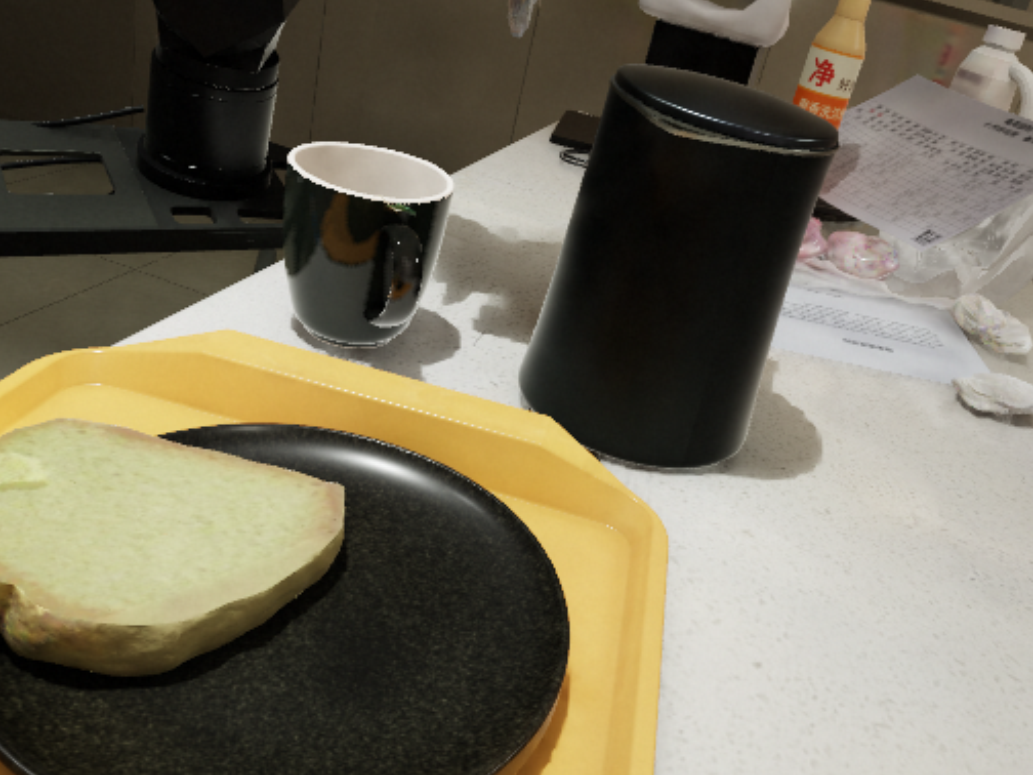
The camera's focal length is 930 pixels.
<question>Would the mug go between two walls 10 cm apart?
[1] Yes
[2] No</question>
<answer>1</answer>
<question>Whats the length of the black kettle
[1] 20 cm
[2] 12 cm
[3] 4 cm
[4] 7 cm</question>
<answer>1</answer>
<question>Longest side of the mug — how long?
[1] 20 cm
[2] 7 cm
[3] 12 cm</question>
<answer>3</answer>
